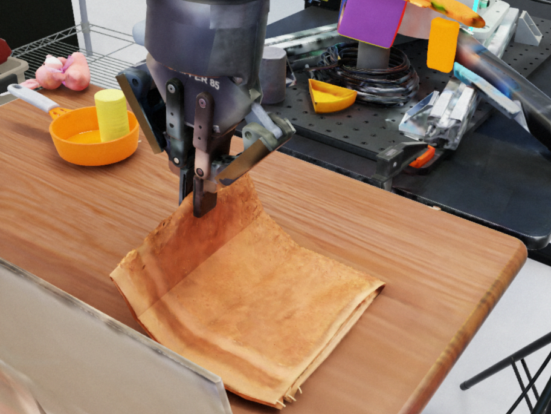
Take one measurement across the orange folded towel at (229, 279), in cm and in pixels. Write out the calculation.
Physical span ≈ 15.6 cm
Edges: (159, 223), (326, 357)
Apparent span = √((326 - 159)² + (357 - 223)²) = 214 px
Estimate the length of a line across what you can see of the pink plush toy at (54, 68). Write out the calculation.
Physical span ≈ 3.6 cm
Edges: (54, 88), (55, 57)
Apparent span = √((55 - 54)² + (88 - 57)²) = 31 px
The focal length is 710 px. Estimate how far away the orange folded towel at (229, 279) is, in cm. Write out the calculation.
Depth = focal length · physical span / apparent span = 710 · 15.6 / 214 = 51.8 cm
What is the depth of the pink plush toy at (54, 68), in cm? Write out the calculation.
Depth = focal length · physical span / apparent span = 710 · 3.6 / 31 = 82.5 cm
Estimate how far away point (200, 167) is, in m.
0.494
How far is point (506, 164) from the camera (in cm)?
85.2
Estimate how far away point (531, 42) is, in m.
1.145
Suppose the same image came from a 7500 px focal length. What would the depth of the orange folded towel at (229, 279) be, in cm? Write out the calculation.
Depth = focal length · physical span / apparent span = 7500 · 15.6 / 214 = 546.7 cm
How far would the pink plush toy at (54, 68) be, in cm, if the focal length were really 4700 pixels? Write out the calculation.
Depth = focal length · physical span / apparent span = 4700 · 3.6 / 31 = 545.8 cm
